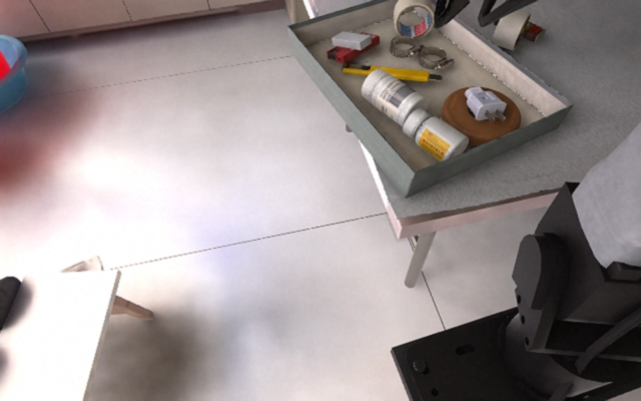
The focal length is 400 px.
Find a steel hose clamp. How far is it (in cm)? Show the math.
Position in the image: (413, 42)
Opposite edges: (390, 46), (424, 46)
Span in the image = 424 - 390 = 34 px
Physical span ~ 4.7 cm
Depth = focal length * physical span / span in the image = 400 * 4.7 / 34 = 55.3 cm
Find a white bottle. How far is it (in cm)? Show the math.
Position in the image: (445, 139)
Opposite edges: (429, 154), (449, 124)
Span in the image = sqrt((449 - 429)**2 + (154 - 124)**2) = 36 px
Physical span ~ 3.7 cm
Depth = focal length * physical span / span in the image = 400 * 3.7 / 36 = 41.1 cm
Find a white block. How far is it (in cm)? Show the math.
Position in the image: (353, 37)
Opposite edges: (332, 37), (370, 43)
Span in the image = sqrt((370 - 332)**2 + (43 - 37)**2) = 38 px
Physical span ~ 5.4 cm
Depth = focal length * physical span / span in the image = 400 * 5.4 / 38 = 56.8 cm
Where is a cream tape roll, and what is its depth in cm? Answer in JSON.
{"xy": [420, 29], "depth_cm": 56.9}
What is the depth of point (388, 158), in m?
0.418
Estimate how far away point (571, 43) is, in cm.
56.3
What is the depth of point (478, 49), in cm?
53.0
